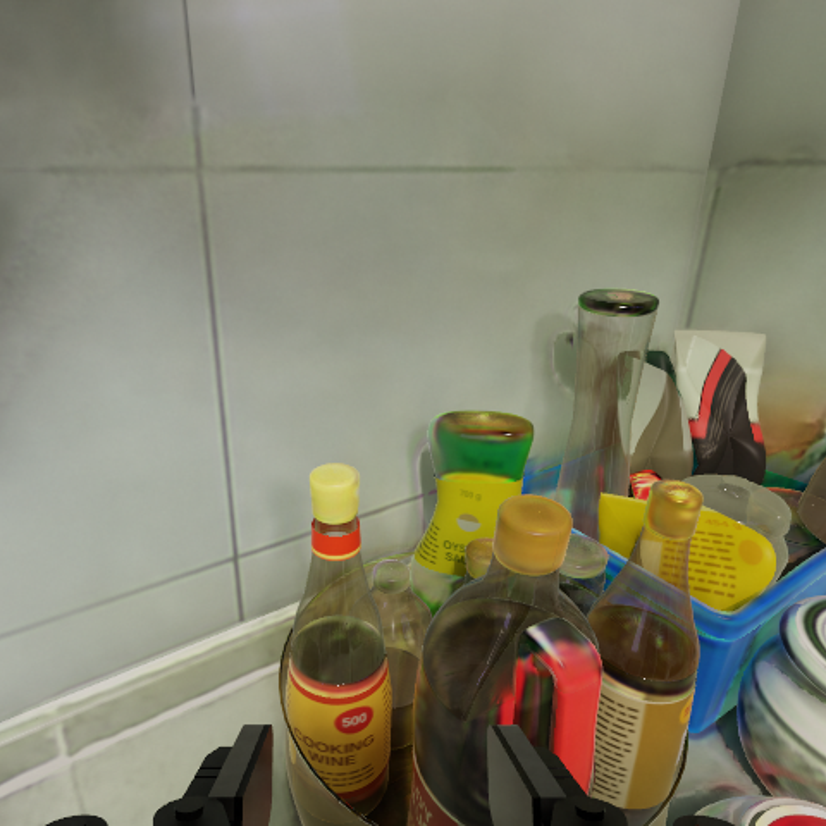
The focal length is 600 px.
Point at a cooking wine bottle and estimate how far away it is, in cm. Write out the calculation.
Pixel: (357, 665)
Edges: (292, 639), (383, 639)
Apparent span = 383 - 292 = 91 px
Real span ~ 5.6 cm
Depth = focal length * real span / apparent span = 600 * 5.6 / 91 = 36.9 cm
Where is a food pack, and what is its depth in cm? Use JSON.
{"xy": [730, 396], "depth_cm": 63.1}
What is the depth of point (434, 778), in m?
0.324
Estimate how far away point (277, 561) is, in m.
0.533
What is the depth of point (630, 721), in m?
0.358
